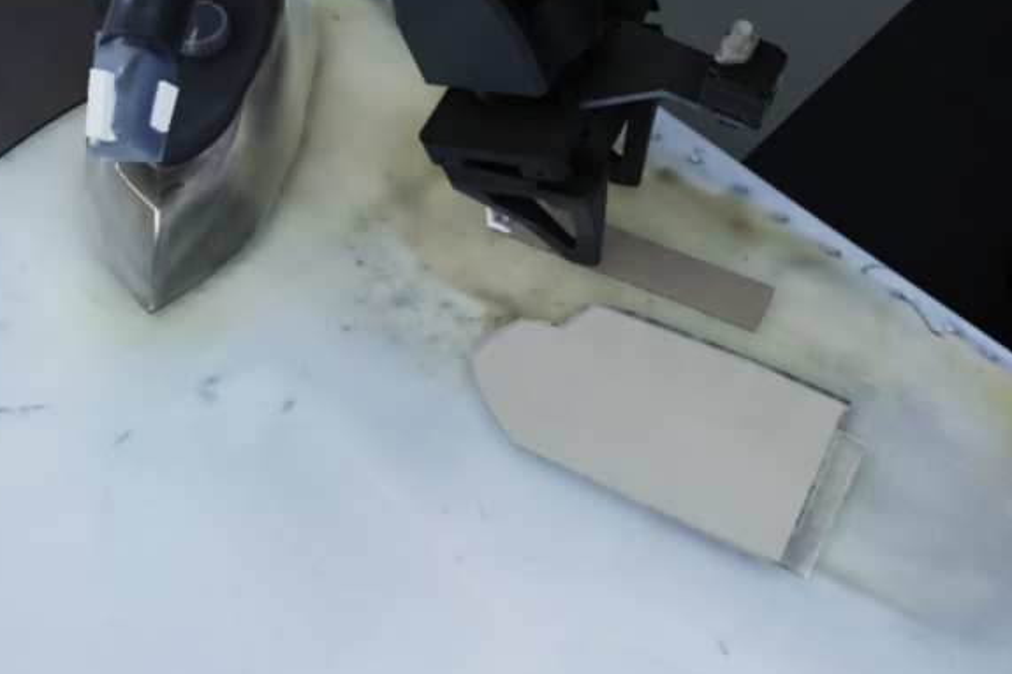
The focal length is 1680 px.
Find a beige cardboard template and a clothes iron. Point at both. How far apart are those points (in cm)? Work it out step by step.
Beige cardboard template: at (704, 453), depth ≈ 68.7 cm
Clothes iron: at (169, 7), depth ≈ 68.2 cm
Gap across the image ≈ 28.4 cm
Depth gap = 68.7 - 68.2 = 0.5 cm
Straight-line distance = √(gap across the image² + depth gap²) = √(28.4² + 0.5²) = 28.4 cm
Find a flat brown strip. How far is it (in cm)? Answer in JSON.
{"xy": [648, 266], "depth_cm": 74.7}
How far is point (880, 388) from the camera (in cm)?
71.5
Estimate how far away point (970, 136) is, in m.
1.425
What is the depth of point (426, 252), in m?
0.752
